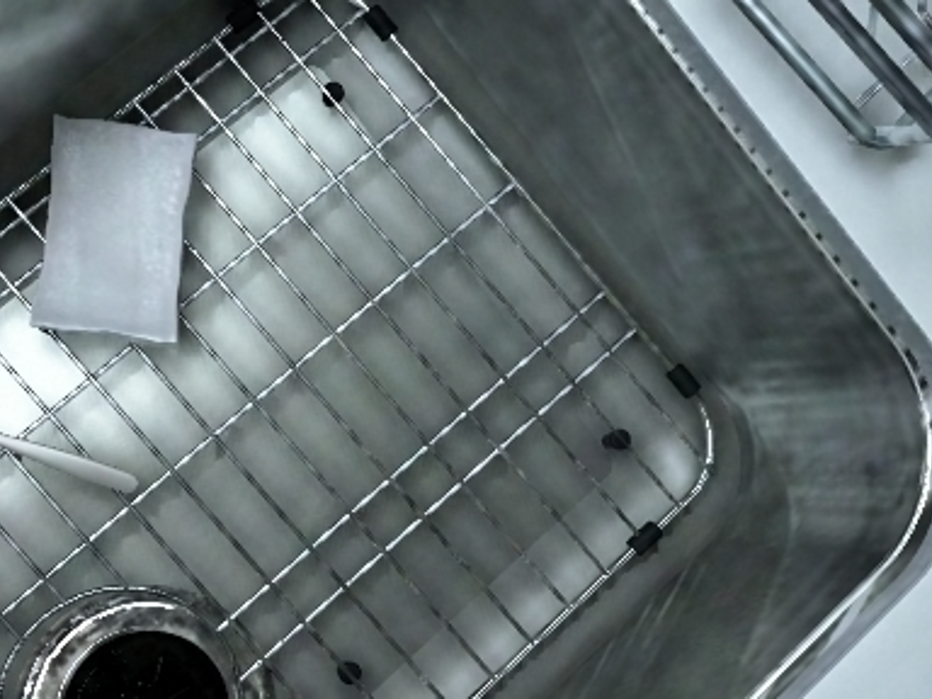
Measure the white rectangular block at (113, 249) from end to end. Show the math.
Physical size ≈ 10.5 cm
Edges: (103, 334), (129, 124)
Apparent size = √((129 - 103)² + (334 - 124)²) = 212 px
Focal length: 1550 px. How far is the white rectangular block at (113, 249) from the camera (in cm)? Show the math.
Depth = focal length · physical size / apparent size = 1550 · 10.5 / 212 = 76.8 cm
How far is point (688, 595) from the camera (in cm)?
77.5
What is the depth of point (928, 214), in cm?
63.7
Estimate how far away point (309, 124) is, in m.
0.836
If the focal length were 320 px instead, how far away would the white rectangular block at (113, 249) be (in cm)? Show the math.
Depth = focal length · physical size / apparent size = 320 · 10.5 / 212 = 15.8 cm
